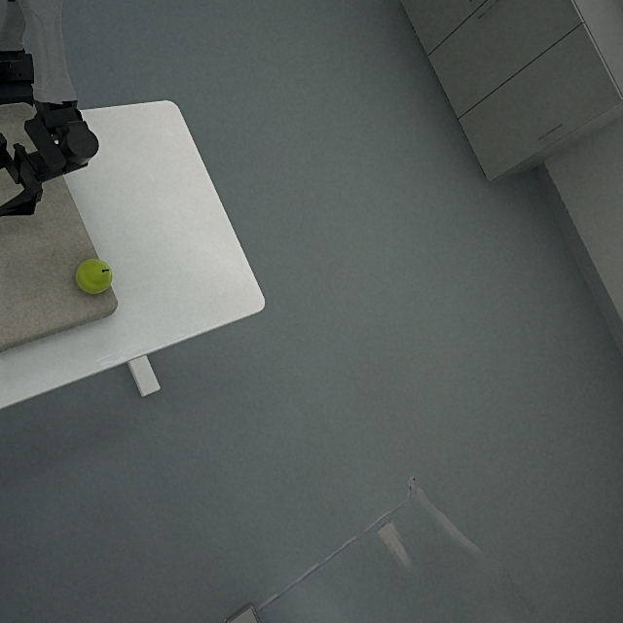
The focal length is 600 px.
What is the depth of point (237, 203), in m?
2.501
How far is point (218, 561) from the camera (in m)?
2.033
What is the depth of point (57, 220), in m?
1.260
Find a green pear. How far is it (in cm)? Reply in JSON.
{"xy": [93, 282], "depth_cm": 120.5}
